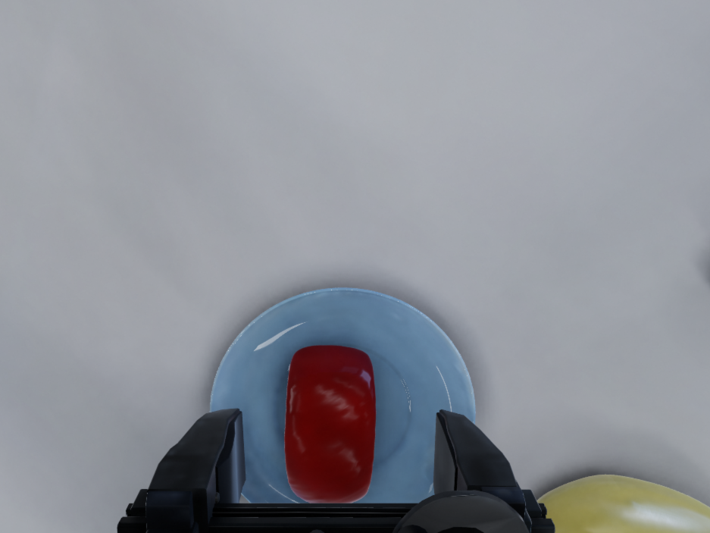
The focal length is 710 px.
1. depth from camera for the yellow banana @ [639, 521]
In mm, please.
236
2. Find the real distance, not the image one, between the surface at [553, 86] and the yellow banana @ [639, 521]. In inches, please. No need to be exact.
6
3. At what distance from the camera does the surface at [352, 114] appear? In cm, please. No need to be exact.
24
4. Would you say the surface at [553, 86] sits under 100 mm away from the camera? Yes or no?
No.
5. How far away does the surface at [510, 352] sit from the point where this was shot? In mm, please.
256
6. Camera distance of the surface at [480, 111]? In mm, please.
240
